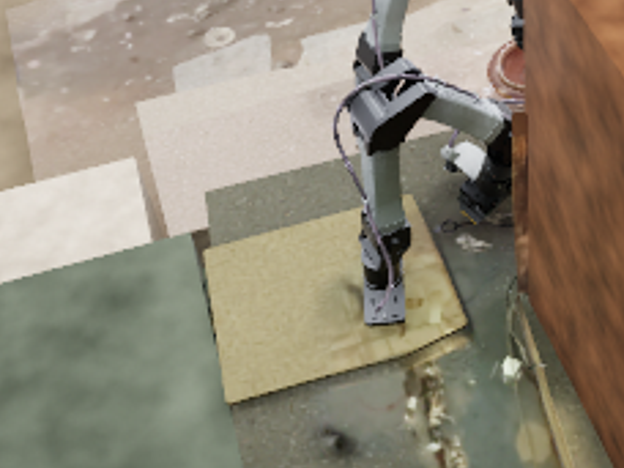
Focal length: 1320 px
What's the z-distance of the tan cardboard sheet @ (277,327) from the camera?
Options: 4.4 metres | 2.3 metres | 0.6 metres | 1.2 metres

2.3 metres

How far does the camera sit from the point at (422,88)?
Options: 3.1 metres | 2.0 metres

2.0 metres

Camera distance of the point at (354,250)?
Options: 2.4 metres | 6.7 metres | 1.4 metres | 4.0 metres

2.4 metres

What's the depth of the point at (381,313) in this frame?
Options: 2.2 metres | 1.3 metres

2.2 metres

What is the distance between the camera and the point at (357,244)?
Options: 1.5 metres | 0.9 metres | 2.4 metres | 3.9 metres

2.4 metres

